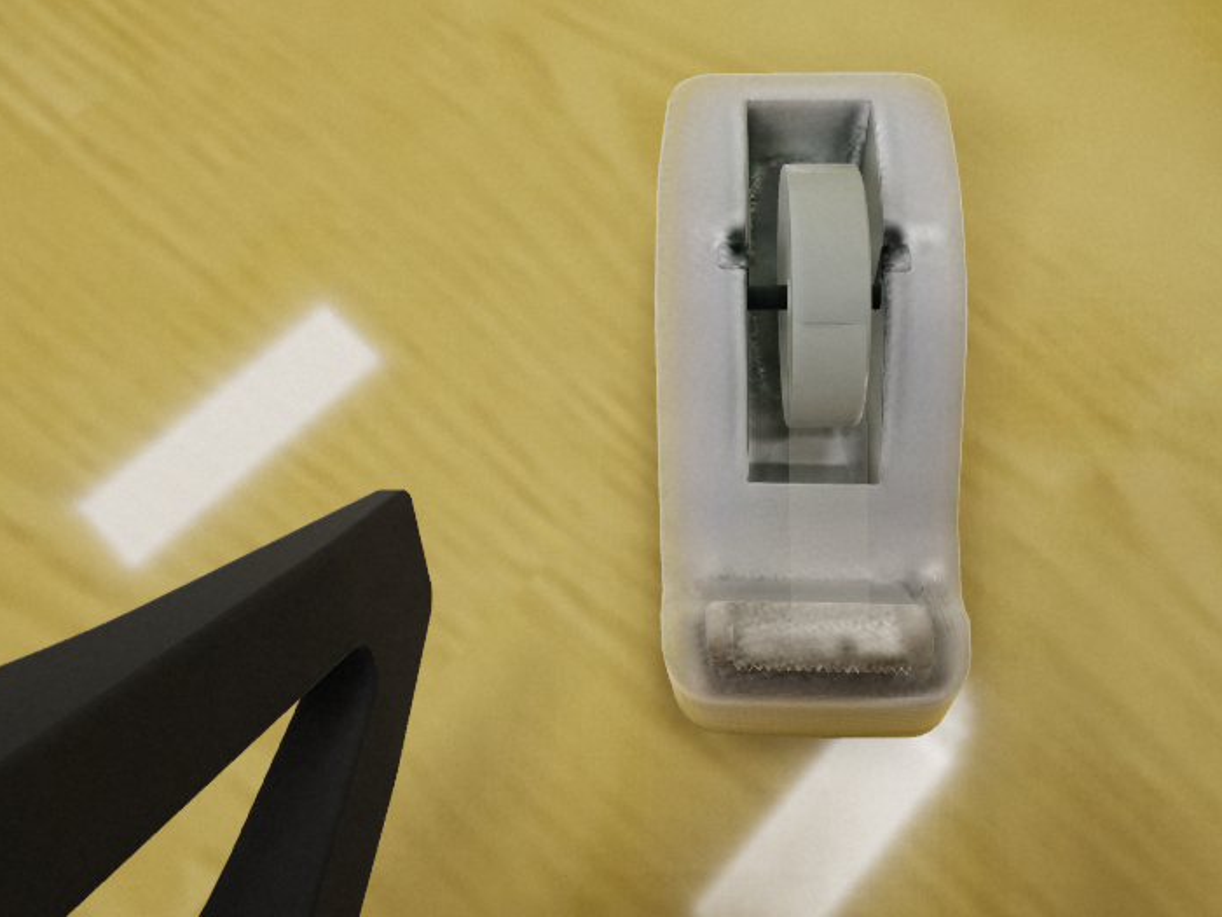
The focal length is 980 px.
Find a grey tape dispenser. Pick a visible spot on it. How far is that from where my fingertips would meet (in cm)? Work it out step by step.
Where the fingertips would meet: at (877, 529), depth: about 9.4 cm
Grey tape dispenser: at (784, 493), depth: about 16.8 cm
Ahead = object depth - fingertip depth = 16.8 - 9.4 = 7.4 cm
Right of the fingertips: about -0.6 cm
Down from the fingertips: about 0.3 cm
Total distance = sqrt(ahead^2 + right^2 + down^2) = sqrt(7.4^2 + (-0.6)^2 + 0.3^2) = 7.4 cm
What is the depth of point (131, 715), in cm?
5.2
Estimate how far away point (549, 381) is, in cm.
20.6
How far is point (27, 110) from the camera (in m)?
0.234
